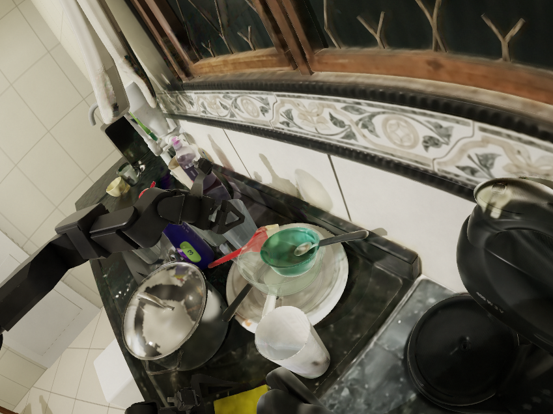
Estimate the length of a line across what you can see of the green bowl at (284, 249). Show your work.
Real size ≈ 11.4 cm
Opposite edges: (263, 242), (316, 258)
Apparent size = √((316 - 263)² + (258 - 242)²) = 55 px
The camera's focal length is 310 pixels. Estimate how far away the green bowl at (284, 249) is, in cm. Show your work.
Distance = focal length × real size / apparent size = 310 × 11.4 / 55 = 64.3 cm
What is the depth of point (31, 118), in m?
1.64
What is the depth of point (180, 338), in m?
0.54
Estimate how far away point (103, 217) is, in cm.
57.9
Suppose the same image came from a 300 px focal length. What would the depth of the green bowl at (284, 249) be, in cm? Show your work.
Distance = focal length × real size / apparent size = 300 × 11.4 / 55 = 62.2 cm
